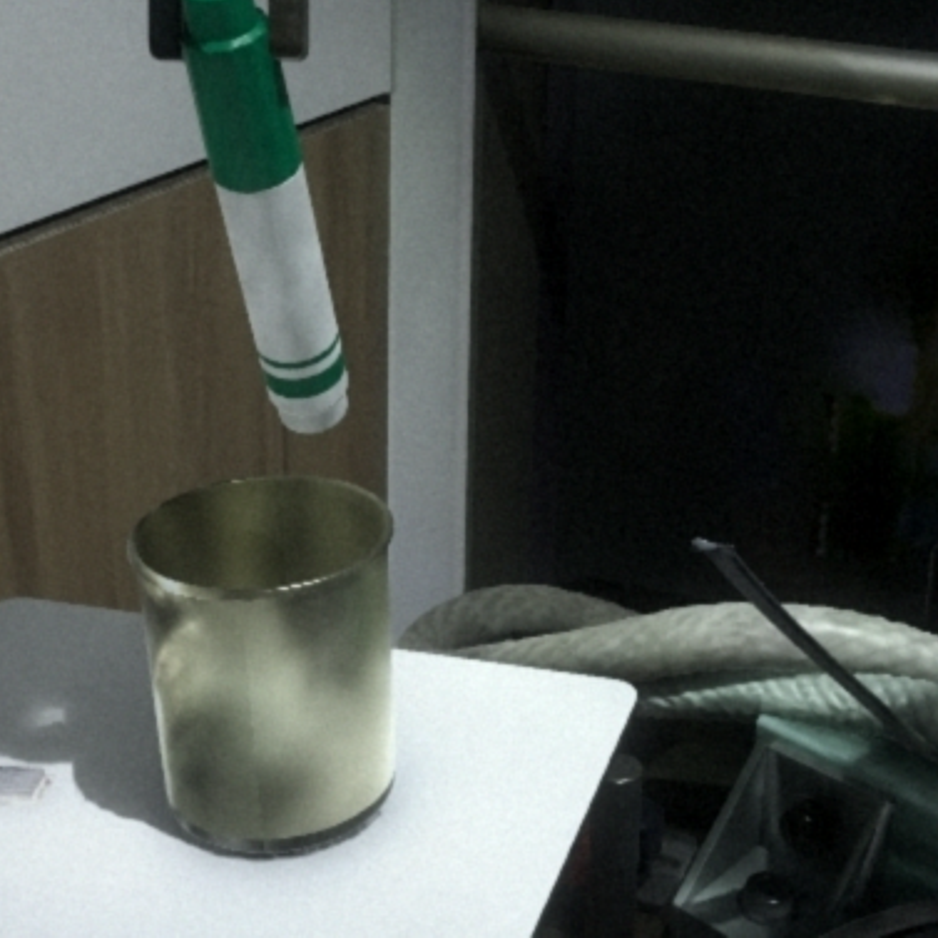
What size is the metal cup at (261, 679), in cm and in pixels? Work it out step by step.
Real size ≈ 9.0 cm
Edge pixels: (259, 475), (263, 853)
Size in pixels = √((263 - 259)² + (853 - 475)²) = 378 px
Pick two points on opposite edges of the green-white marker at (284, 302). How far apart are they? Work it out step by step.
Real size ≈ 1.8 cm
Edge pixels: (249, 311), (330, 292)
Size in pixels = √((330 - 249)² + (311 - 292)²) = 83 px
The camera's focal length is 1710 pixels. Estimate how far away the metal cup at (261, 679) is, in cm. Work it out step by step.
Depth = focal length × real size / size in pixels = 1710 × 9.0 / 378 = 40.7 cm
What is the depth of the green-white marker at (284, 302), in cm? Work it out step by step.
Depth = focal length × real size / size in pixels = 1710 × 1.8 / 83 = 37.1 cm
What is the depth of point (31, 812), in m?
0.419
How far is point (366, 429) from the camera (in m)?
1.200
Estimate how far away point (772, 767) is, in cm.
46.2
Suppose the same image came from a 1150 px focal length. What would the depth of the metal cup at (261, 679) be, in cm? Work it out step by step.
Depth = focal length × real size / size in pixels = 1150 × 9.0 / 378 = 27.4 cm
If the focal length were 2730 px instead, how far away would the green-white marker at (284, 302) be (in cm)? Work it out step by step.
Depth = focal length × real size / size in pixels = 2730 × 1.8 / 83 = 59.2 cm
